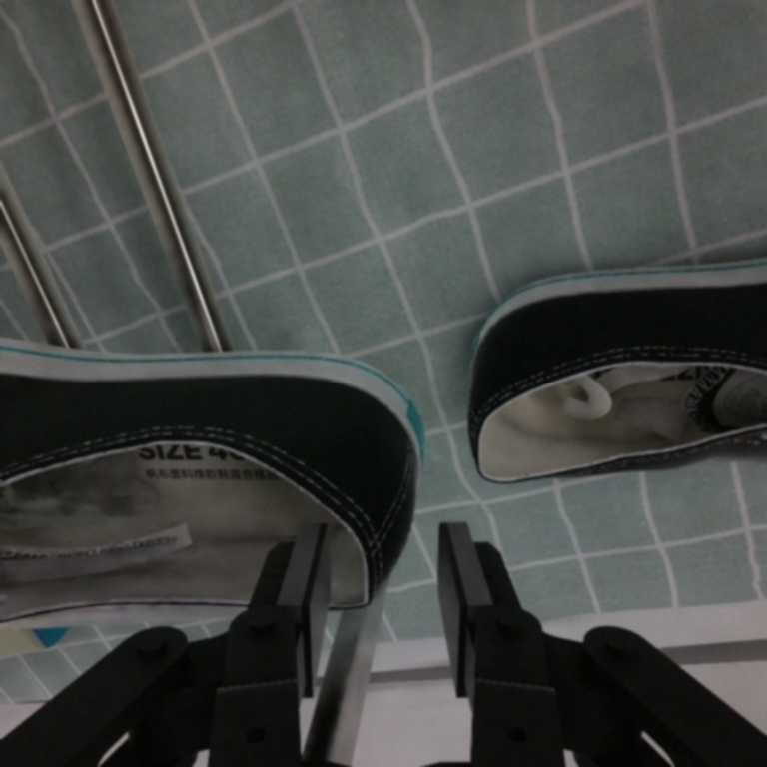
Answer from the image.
Where does the metal shoe rack @ (175, 237) sit laterally compared with the fingertips? -> 70 mm to the left
Where does point (126, 0) sit laterally compared with the fingertips? -> 102 mm to the left
Where does point (228, 315) sit laterally compared with the fingertips? -> 75 mm to the left
Where does point (96, 570) sit laterally compared with the fingertips? -> 93 mm to the left
How far is point (228, 315) beyond where the jaws currently end, along the gripper axis? -> approx. 157 mm
Along the gripper's pointing direction, would the metal shoe rack @ (175, 237) lie beyond a 40 mm advance? -> yes
Up or down, and how much, to bring the fingers in line with point (228, 315) in the wrist camera picture? -> 38 mm up
